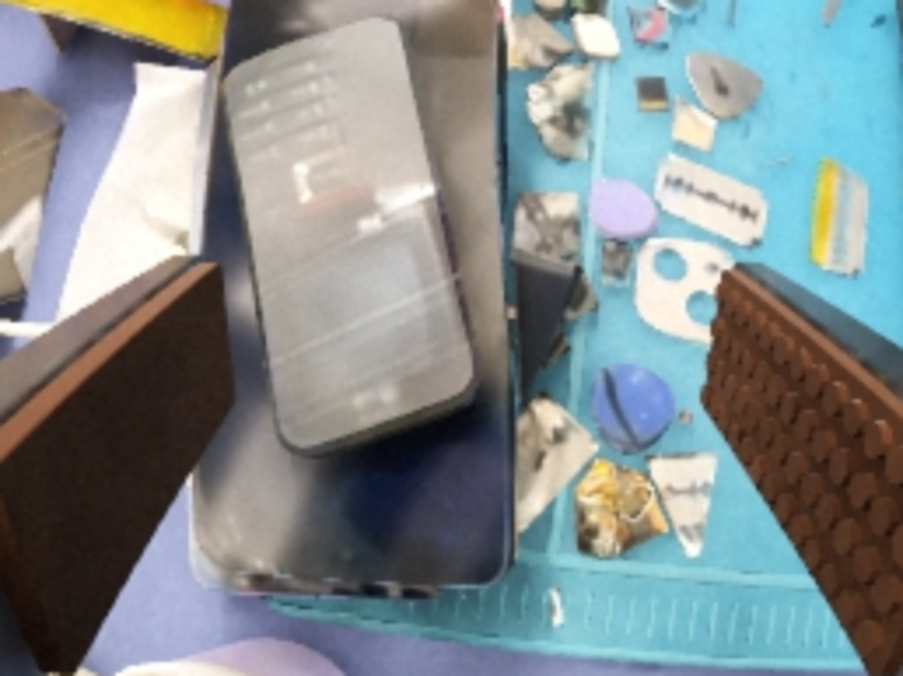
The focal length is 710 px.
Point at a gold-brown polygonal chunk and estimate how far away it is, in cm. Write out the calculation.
Position in the image: (600, 509)
Edge pixels: (621, 465), (621, 553)
Size in pixels = 553 - 465 = 88 px
Real size ≈ 2.7 cm
Distance = focal length * real size / size in pixels = 710 * 2.7 / 88 = 21.8 cm
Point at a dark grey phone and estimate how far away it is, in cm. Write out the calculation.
Position in the image: (327, 208)
Edge pixels: (248, 259), (447, 214)
Size in pixels = sqrt((447 - 248)^2 + (259 - 214)^2) = 204 px
Real size ≈ 4.6 cm
Distance = focal length * real size / size in pixels = 710 * 4.6 / 204 = 16.0 cm
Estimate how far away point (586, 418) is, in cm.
22.2
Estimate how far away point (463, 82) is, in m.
0.18
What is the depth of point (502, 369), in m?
0.17
